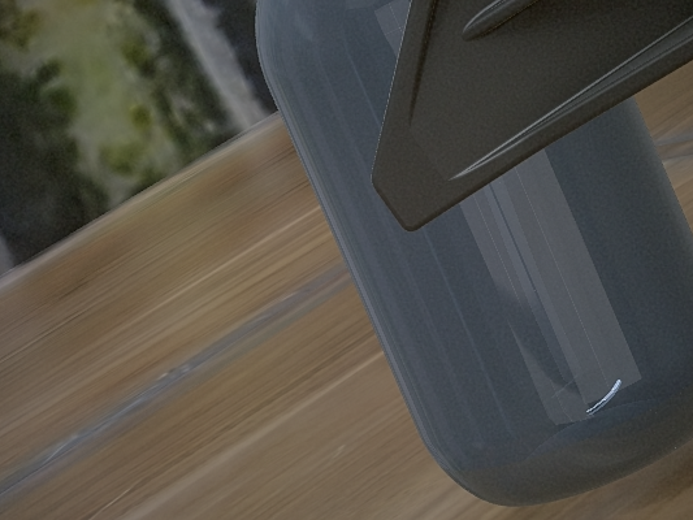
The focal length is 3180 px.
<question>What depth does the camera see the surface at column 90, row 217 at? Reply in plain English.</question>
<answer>The surface at column 90, row 217 lies at roughly 118 cm from the camera.</answer>
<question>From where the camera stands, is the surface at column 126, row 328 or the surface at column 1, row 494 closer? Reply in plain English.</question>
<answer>In the comparison between the surface at column 126, row 328 and the surface at column 1, row 494, the closer to the camera is the surface at column 1, row 494.</answer>
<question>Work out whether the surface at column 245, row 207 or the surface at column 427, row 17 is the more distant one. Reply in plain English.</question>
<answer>Seen from the camera, of the surface at column 245, row 207 and the surface at column 427, row 17 the further one is the surface at column 245, row 207.</answer>
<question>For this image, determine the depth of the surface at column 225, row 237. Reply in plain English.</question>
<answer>Relative to the camera, the surface at column 225, row 237 sits at a depth of 101 cm.</answer>
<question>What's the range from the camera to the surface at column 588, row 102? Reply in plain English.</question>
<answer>From the viewpoint of this photo, the surface at column 588, row 102 is 55 cm away.</answer>
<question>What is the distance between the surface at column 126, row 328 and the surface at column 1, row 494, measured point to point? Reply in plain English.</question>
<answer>A straight line from the surface at column 126, row 328 to the surface at column 1, row 494 would be 14 cm long.</answer>
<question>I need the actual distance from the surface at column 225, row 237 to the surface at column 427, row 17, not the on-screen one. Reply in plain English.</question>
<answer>Taking depth into account, the surface at column 225, row 237 and the surface at column 427, row 17 are 46 cm apart.</answer>
